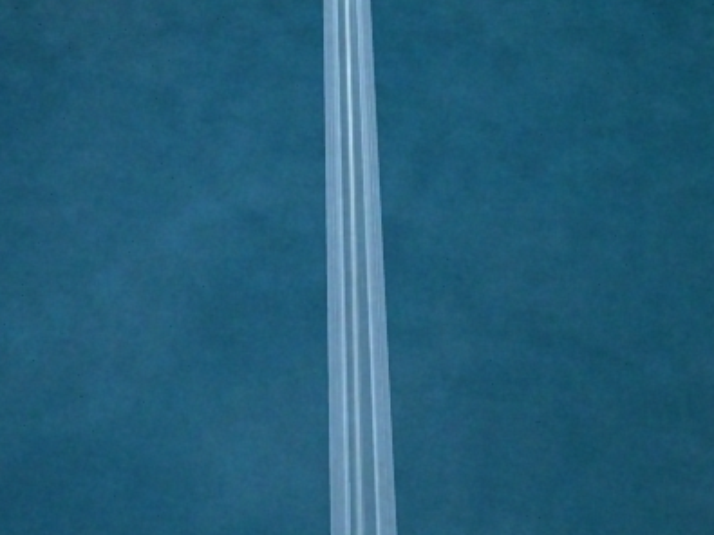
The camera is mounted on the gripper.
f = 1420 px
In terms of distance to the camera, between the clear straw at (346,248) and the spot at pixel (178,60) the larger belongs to the spot at pixel (178,60).
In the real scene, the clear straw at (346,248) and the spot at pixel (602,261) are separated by 5.1 centimetres, point to point.
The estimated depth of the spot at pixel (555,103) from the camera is 30.9 centimetres.
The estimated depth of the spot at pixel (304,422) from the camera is 25.5 centimetres.
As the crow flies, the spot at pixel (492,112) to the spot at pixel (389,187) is 3.1 centimetres.
